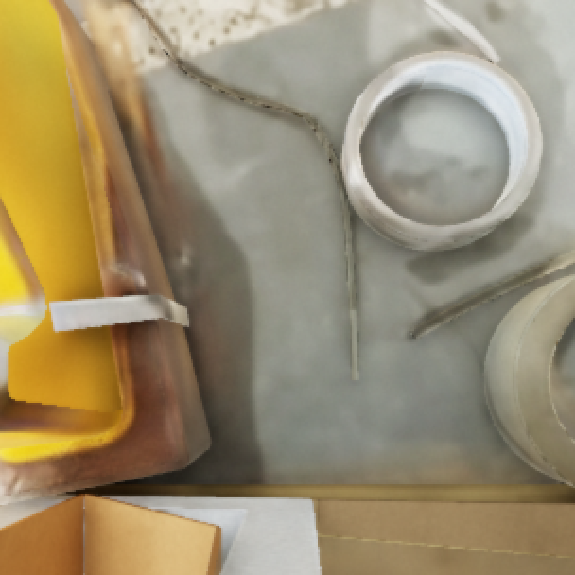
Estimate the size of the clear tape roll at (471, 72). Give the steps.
Physical span: about 9.3 cm
Edges: (366, 223), (511, 77)
Span in pixels = sqrt((511 - 366)^2 + (223 - 77)^2) = 206 px
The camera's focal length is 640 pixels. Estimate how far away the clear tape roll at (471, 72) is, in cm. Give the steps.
Distance from the camera = focal length * physical span / span in pixels = 640 * 9.3 / 206 = 28.9 cm
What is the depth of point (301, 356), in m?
0.32
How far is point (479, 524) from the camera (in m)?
0.27
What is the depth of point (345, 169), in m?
0.30
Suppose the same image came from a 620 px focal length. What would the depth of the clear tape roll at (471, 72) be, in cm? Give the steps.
Distance from the camera = focal length * physical span / span in pixels = 620 * 9.3 / 206 = 28.0 cm
